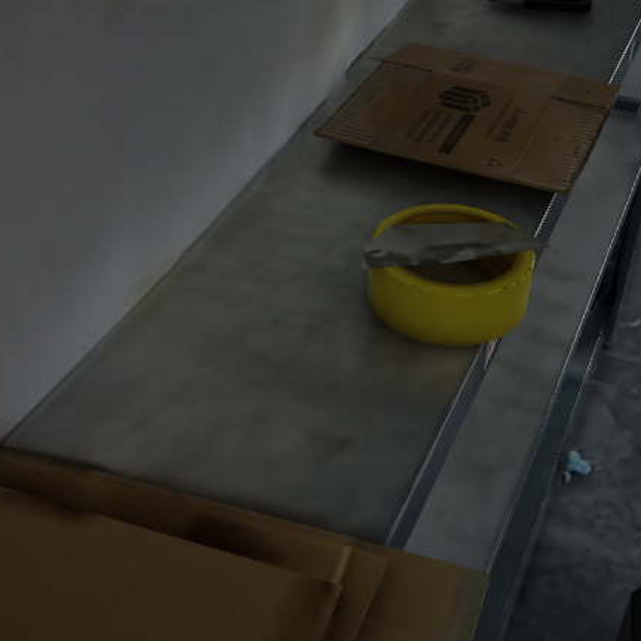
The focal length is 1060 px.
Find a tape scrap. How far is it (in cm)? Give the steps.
Position in the image: (442, 242)
Edges: (365, 248), (529, 235)
Apparent span = sqrt((529 - 365)^2 + (248 - 235)^2) = 165 px
Physical span: about 10.0 cm
Depth = focal length * physical span / apparent span = 1060 * 10.0 / 165 = 64.2 cm
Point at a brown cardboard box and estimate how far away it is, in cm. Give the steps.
Position in the image: (521, 106)
Edges: (359, 87), (596, 141)
Apparent span = sqrt((596 - 359)^2 + (141 - 87)^2) = 243 px
Physical span: about 18.6 cm
Depth = focal length * physical span / apparent span = 1060 * 18.6 / 243 = 81.1 cm
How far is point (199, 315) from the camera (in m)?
0.609
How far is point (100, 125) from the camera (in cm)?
49.8
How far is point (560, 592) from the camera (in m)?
1.536
